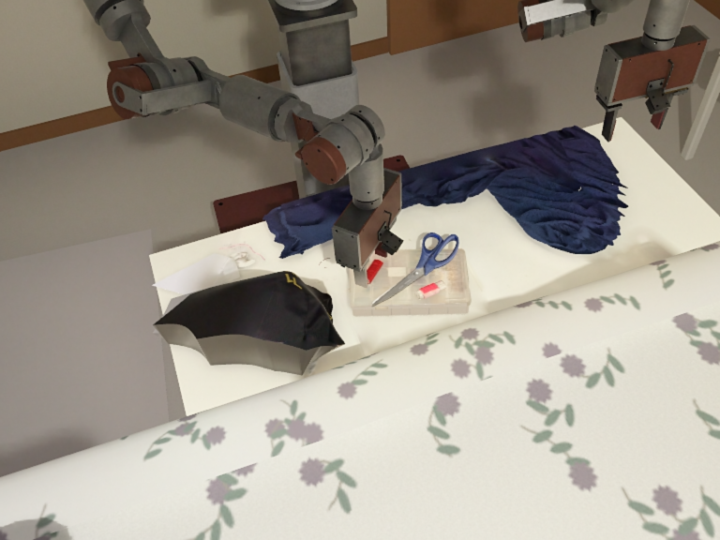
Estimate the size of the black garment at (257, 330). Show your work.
Actual span: about 25.5 cm
Endpoints: (186, 346), (331, 314)
Span in the image = sqrt((331 - 186)^2 + (346 - 314)^2) = 148 px
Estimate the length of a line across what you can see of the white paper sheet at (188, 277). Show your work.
Actual span: about 14.0 cm
Endpoints: (160, 287), (235, 262)
Span in the image = sqrt((235 - 160)^2 + (287 - 262)^2) = 79 px
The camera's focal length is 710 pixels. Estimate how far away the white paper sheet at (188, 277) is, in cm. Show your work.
Depth = focal length * actual span / span in the image = 710 * 14.0 / 79 = 125.8 cm
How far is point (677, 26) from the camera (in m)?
1.020
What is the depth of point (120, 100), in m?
1.048
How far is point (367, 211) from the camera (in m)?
1.079
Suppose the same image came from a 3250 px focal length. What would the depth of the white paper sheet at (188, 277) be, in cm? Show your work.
Depth = focal length * actual span / span in the image = 3250 * 14.0 / 79 = 575.9 cm
